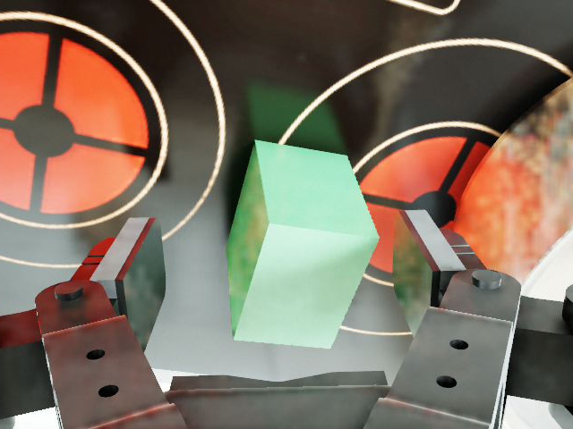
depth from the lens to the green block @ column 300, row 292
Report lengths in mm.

About 150 mm

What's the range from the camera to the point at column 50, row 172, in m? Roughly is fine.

About 0.16 m

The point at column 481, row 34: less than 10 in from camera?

Yes

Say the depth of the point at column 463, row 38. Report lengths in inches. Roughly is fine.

About 6 in

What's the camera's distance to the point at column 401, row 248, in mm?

About 148 mm

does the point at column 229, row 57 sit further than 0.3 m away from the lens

No

